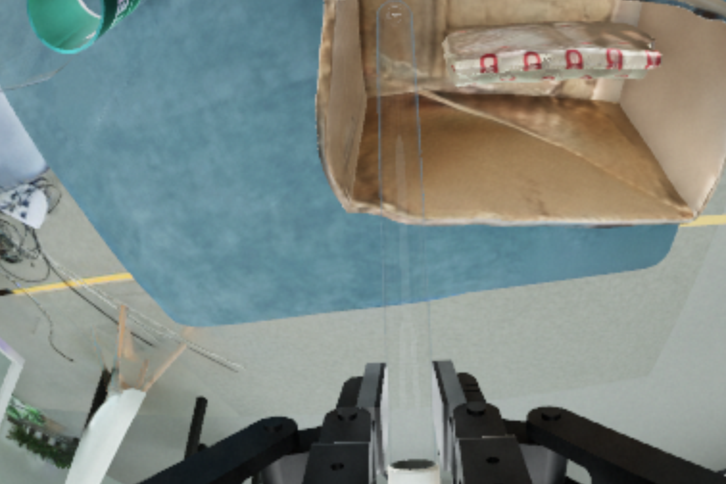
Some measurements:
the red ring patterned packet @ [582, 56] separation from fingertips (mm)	227
